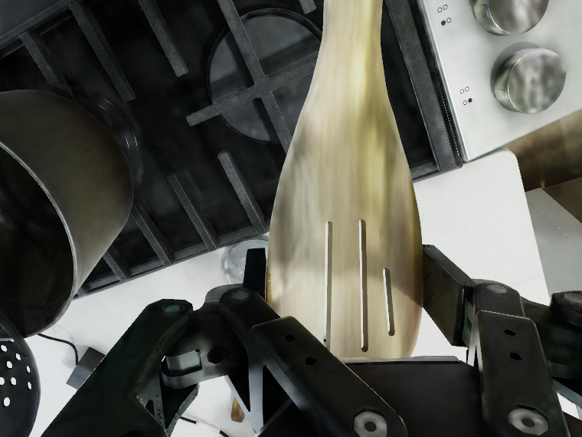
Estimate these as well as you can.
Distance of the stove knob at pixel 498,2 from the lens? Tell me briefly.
Close to 312 mm.
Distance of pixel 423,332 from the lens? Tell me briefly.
Close to 491 mm.
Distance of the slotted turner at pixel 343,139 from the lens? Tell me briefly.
Close to 141 mm.
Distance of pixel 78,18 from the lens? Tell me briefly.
Close to 324 mm.
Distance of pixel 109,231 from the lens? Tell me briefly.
Close to 336 mm.
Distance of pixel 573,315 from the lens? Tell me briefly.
Close to 114 mm.
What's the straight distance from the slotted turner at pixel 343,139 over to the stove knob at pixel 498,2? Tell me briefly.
It's about 261 mm.
